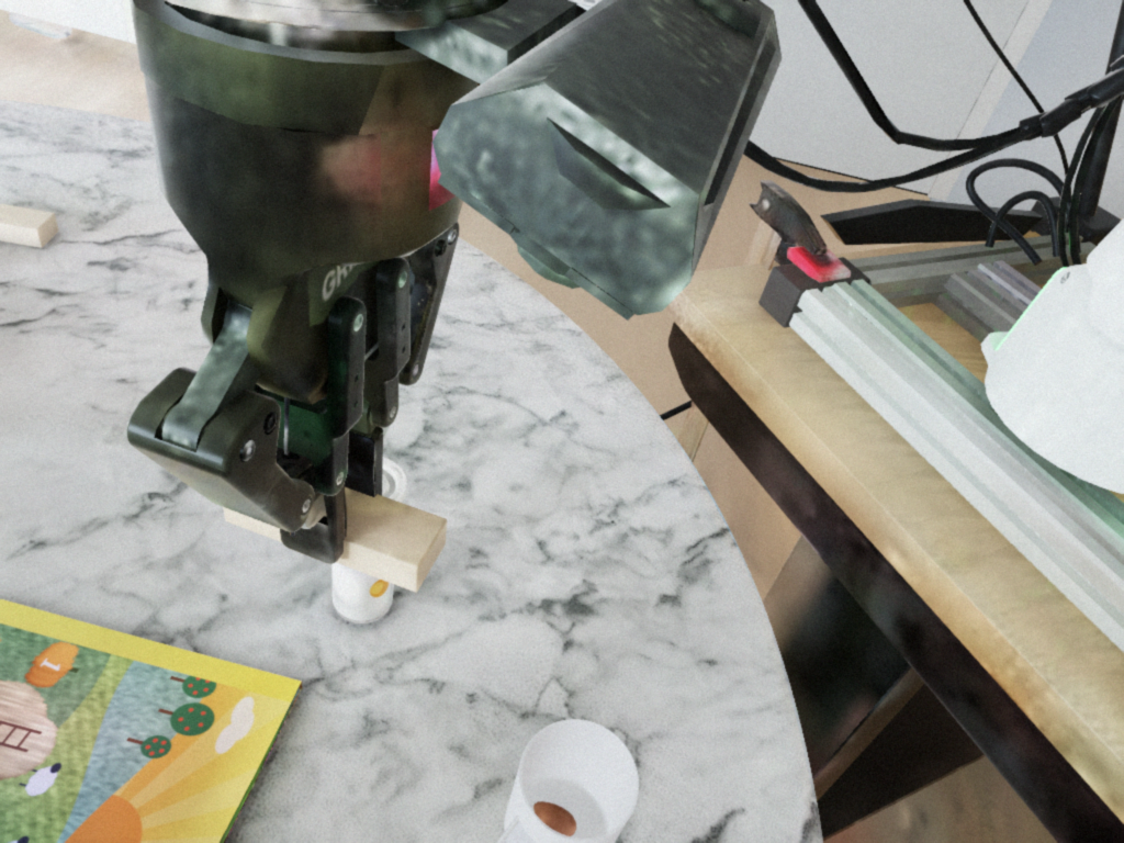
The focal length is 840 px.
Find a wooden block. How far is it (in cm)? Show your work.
Position in the image: (411, 540)
Edge pixels: (373, 576), (399, 502)
Apparent span = sqrt((399 - 373)^2 + (576 - 502)^2) = 78 px
Real span: about 2.7 cm
Distance = focal length * real span / apparent span = 840 * 2.7 / 78 = 29.1 cm
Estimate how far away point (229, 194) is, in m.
0.178
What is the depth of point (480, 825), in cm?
34.3
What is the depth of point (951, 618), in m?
0.543
